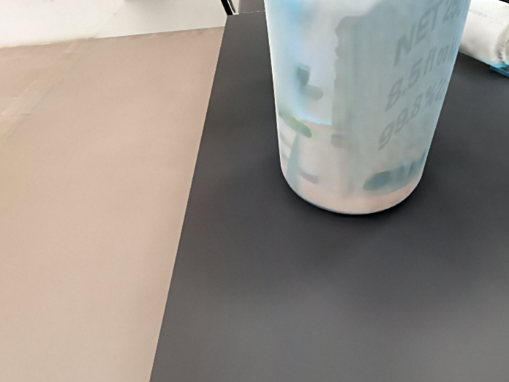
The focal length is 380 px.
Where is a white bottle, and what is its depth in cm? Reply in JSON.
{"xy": [348, 2], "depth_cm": 8.9}
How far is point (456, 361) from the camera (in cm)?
10.2
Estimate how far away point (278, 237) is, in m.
0.140
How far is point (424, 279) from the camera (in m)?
0.122
